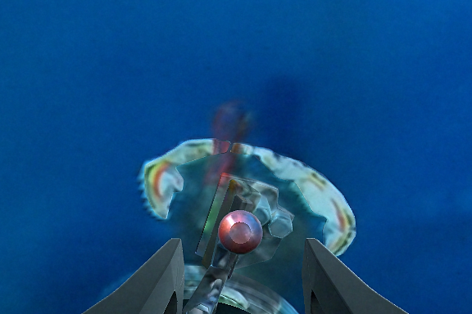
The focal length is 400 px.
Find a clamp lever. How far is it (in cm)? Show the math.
Location: (236, 228)
Opposite edges: (219, 225), (261, 239)
Apparent size = sqrt((261 - 219)^2 + (239 - 225)^2) = 44 px
Actual size: about 1.4 cm
Depth = focal length * actual size / apparent size = 400 * 1.4 / 44 = 12.7 cm
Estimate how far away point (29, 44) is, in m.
0.186
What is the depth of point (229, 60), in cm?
17.7
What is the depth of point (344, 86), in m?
0.176
